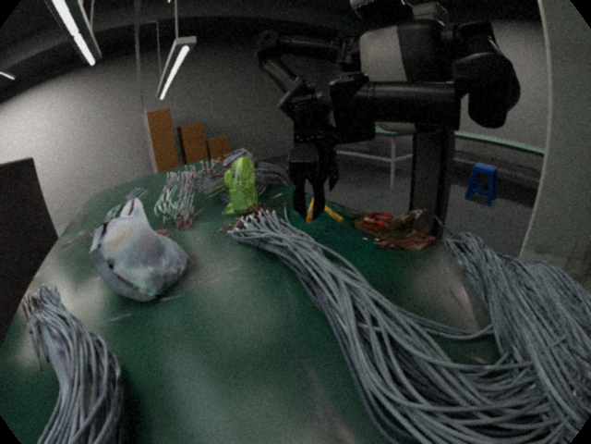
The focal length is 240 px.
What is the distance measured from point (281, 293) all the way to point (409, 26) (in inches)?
28.43

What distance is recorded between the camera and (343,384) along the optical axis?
0.832 feet

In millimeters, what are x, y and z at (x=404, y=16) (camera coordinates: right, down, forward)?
(304, -576, 460)

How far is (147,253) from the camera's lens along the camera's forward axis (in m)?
0.437

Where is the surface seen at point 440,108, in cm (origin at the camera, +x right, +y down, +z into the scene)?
(21.9, -17.1, 29.5)

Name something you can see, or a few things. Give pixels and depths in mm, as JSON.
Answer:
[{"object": "white bag", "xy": [118, 254], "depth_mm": 378}, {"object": "green fan", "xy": [237, 174], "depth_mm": 705}]

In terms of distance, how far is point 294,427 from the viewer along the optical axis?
0.675ft

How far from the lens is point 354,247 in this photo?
1.777 feet

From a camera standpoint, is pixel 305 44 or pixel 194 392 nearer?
pixel 194 392

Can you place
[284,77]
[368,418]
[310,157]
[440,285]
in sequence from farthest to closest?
[284,77]
[440,285]
[310,157]
[368,418]

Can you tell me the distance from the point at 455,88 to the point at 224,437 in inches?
20.83

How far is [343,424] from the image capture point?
204 millimetres

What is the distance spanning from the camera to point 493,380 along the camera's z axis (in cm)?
18.8

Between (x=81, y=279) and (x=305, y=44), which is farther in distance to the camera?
(x=305, y=44)

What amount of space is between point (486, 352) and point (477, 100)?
387 mm

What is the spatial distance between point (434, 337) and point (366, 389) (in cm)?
14.2

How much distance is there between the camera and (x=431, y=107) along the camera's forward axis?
30.2cm

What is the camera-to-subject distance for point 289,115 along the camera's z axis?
2.330 feet
